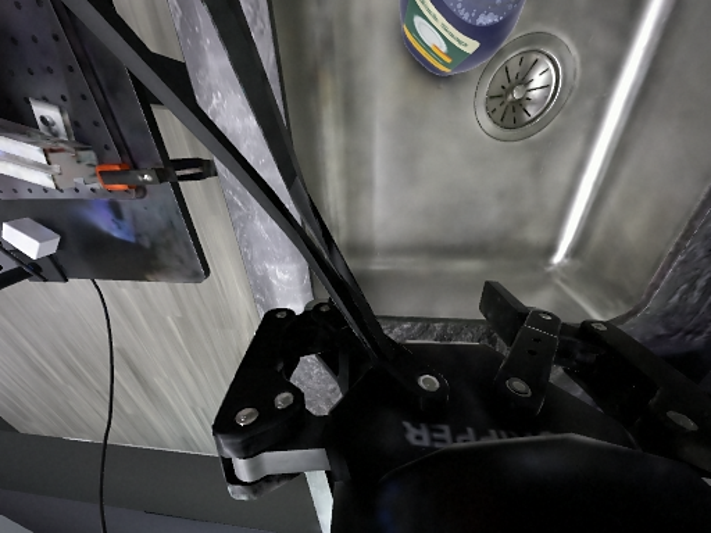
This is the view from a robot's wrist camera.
**Would the sink strainer seen at (517,86) be farther from the viewpoint than the surface at (240,489)?
(A) No (B) Yes**
(B)

**Would the surface at (378,108) be farther from the viewpoint than the surface at (342,226)?
(A) No (B) Yes**
(A)

**Would the surface at (708,36) be farther from the viewpoint than the surface at (370,396)?
(A) Yes (B) No**
(A)

**Camera-to-surface at (386,217) range?
(A) 9.0 inches (B) 16.4 inches (C) 4.9 inches (D) 30.0 inches**
(B)

**Is distance camera to the surface at (442,170) smaller than 11 inches?
(A) No (B) Yes**
(A)

**How far are the surface at (240,489) and the sink strainer seen at (517,86) from each other?
(A) 18.1 inches (B) 11.6 inches (C) 28.3 inches**
(A)

**Distance of the surface at (370,396) relative to the surface at (378,108)?
(A) 27.2 inches (B) 14.8 inches**
(B)

